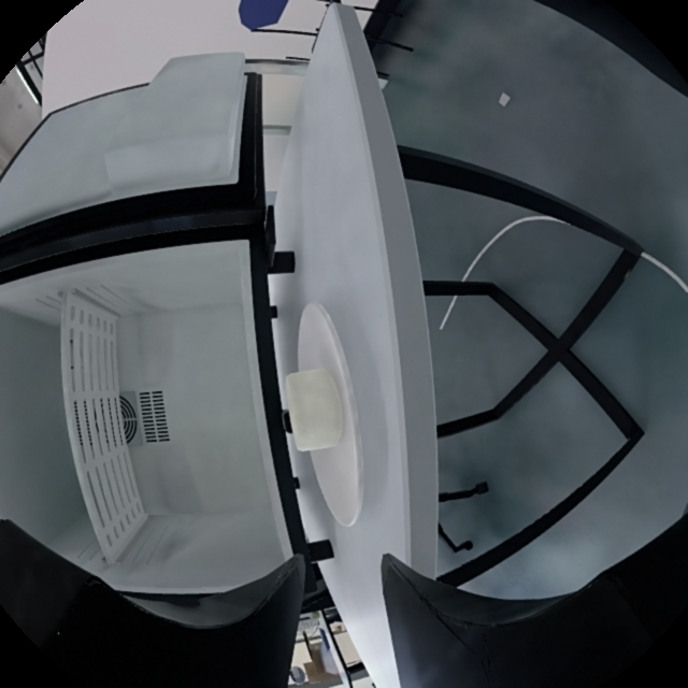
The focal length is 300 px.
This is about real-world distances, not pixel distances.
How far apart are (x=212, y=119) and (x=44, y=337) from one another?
1.581 ft

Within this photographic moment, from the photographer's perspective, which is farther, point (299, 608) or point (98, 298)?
point (98, 298)

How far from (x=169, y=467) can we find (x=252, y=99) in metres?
0.60

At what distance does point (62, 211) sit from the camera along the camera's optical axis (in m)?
0.19

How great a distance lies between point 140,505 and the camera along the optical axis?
14.94 inches

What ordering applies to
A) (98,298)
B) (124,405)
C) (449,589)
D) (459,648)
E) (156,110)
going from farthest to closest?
(124,405) → (98,298) → (156,110) → (449,589) → (459,648)

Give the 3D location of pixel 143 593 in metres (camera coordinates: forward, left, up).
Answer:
(0.201, 0.235, -0.293)

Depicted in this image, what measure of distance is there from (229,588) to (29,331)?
504mm

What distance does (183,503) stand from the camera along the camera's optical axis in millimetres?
416

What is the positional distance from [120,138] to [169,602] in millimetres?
344

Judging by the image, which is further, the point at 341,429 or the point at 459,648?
the point at 341,429

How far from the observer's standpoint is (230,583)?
0.798 feet

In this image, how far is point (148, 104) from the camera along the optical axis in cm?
20.7

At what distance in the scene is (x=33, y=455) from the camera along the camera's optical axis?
0.26m

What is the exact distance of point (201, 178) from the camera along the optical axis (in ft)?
0.78

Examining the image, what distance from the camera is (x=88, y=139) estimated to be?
9.03 inches

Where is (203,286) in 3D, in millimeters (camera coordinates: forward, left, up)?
(378, 196, 80)
